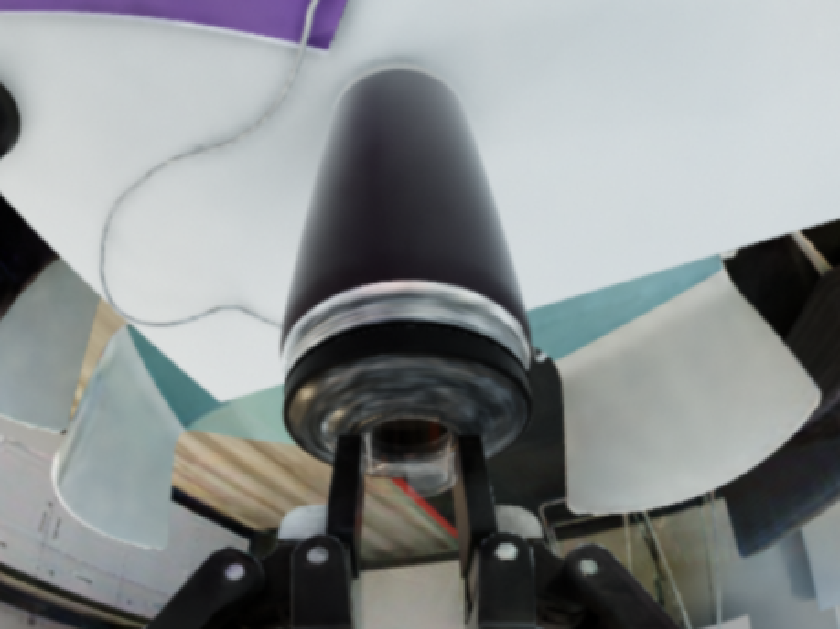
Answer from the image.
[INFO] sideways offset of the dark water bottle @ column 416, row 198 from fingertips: Right: 0.3 cm
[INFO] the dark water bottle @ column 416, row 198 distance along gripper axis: 5.0 cm
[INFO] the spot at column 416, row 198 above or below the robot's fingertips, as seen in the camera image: Above
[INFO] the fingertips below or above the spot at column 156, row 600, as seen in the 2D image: Above
